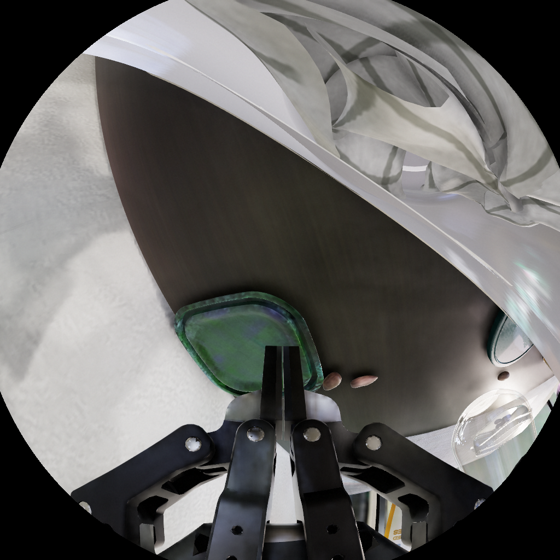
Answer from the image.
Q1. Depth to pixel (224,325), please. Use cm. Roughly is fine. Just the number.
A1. 12

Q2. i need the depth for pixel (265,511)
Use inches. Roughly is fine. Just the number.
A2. 1

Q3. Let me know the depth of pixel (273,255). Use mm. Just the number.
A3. 102

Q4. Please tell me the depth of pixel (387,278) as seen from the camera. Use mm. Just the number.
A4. 94

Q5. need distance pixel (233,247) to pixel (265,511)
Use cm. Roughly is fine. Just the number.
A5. 11

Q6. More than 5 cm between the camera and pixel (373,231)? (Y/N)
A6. Y

